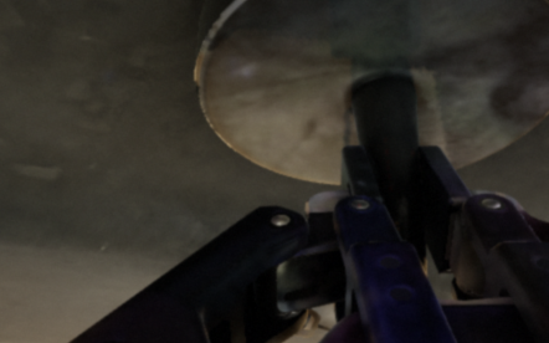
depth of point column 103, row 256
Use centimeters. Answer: Close to 32.4cm.
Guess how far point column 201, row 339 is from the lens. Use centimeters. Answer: The camera is 8.8cm from point column 201, row 339.
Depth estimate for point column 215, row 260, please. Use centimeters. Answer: 10.8cm or so.
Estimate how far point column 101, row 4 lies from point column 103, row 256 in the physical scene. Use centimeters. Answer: It's about 17.5cm.
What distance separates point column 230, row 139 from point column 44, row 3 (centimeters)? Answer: They're about 7.5cm apart.
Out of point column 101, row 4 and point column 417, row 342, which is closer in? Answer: Point column 417, row 342.
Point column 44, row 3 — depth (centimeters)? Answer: The camera is 18.8cm from point column 44, row 3.
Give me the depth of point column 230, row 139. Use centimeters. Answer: 20.0cm or so.
